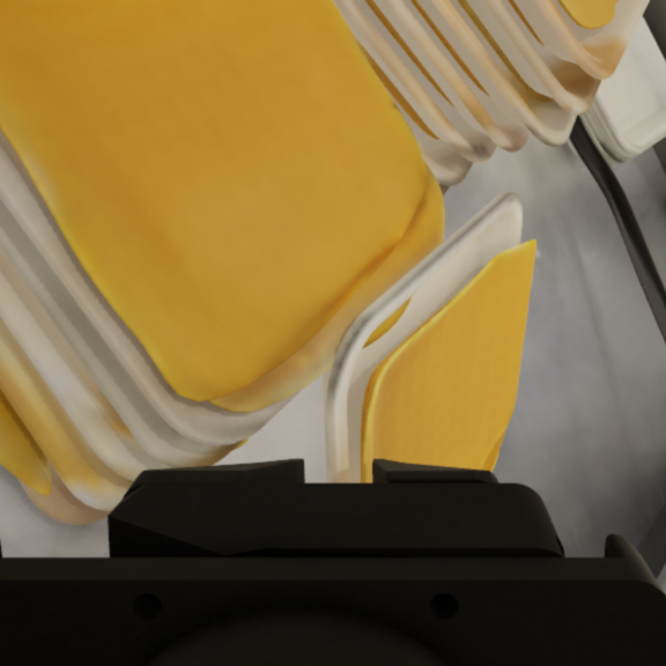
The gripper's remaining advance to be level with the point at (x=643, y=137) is 32.8cm.
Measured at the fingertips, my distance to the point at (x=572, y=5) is 20.2cm.
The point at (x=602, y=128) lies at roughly 48.8cm from the camera.
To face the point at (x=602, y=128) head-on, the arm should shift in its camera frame up.
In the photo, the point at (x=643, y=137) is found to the right of the gripper.
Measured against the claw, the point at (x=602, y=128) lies right.
